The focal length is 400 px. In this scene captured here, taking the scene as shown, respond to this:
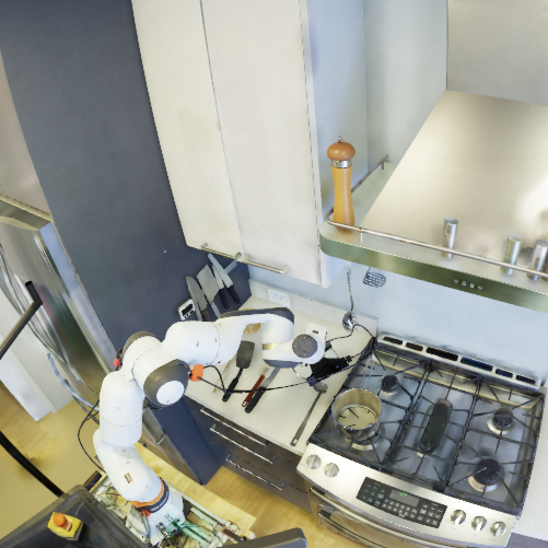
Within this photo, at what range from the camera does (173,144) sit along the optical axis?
1.27 meters

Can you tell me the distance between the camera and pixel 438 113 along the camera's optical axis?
817 mm

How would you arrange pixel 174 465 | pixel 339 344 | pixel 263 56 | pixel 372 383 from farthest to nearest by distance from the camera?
pixel 174 465 > pixel 339 344 > pixel 372 383 > pixel 263 56

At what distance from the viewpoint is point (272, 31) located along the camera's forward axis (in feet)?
2.78

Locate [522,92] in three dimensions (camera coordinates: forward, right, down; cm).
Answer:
(69.5, 53.2, -39.2)

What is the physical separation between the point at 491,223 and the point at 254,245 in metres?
0.78

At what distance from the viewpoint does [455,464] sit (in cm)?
116.4

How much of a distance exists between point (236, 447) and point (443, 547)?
1.03 meters

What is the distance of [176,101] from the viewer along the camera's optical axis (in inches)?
45.37

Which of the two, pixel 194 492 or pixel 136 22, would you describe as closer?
pixel 136 22

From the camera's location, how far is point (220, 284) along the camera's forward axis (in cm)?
180.1

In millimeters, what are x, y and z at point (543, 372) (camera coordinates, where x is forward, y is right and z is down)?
(1325, 1056, 409)

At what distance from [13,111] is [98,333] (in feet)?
2.57

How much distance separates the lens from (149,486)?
0.92 m

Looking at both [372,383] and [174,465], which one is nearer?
[372,383]

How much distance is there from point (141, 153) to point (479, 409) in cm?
154.8

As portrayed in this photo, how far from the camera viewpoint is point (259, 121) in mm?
1033
